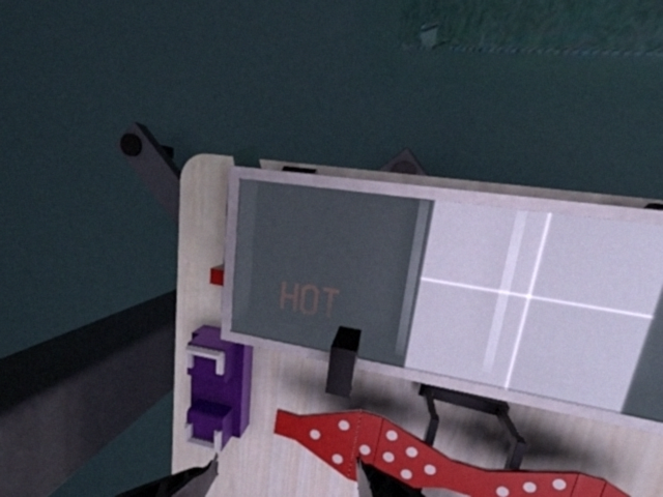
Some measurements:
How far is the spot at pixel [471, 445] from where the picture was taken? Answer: About 23.9 centimeters from the camera.
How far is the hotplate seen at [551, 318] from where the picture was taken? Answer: About 15.9 centimeters from the camera.
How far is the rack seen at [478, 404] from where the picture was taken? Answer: About 22.5 centimeters from the camera.
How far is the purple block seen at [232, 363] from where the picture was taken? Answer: About 24.6 centimeters from the camera.
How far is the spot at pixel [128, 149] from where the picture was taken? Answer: About 75.0 centimeters from the camera.
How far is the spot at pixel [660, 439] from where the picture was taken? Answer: About 21.1 centimeters from the camera.
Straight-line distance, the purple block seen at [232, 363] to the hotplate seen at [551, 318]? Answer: roughly 22.8 centimeters
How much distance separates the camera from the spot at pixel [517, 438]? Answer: Around 18.9 centimeters.
